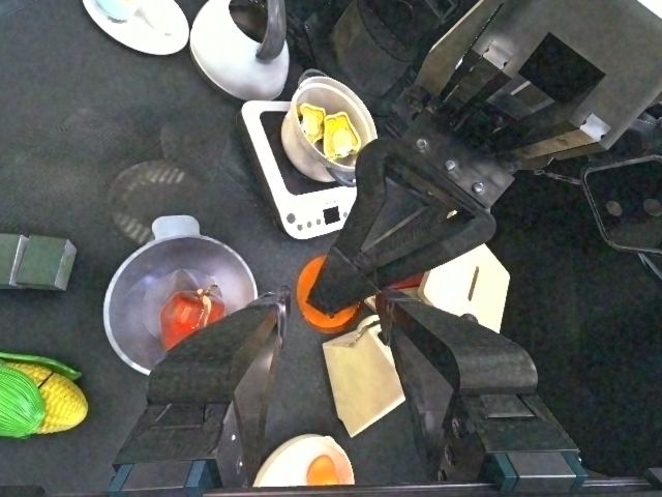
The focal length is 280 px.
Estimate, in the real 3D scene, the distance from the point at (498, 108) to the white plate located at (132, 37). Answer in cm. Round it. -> 40
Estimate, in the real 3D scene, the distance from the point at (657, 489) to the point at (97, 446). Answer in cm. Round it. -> 33
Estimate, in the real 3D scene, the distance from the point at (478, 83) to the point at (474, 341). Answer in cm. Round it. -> 6
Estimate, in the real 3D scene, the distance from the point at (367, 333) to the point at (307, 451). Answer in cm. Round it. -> 16
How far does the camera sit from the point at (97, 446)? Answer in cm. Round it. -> 23
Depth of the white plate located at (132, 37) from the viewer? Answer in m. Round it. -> 0.31
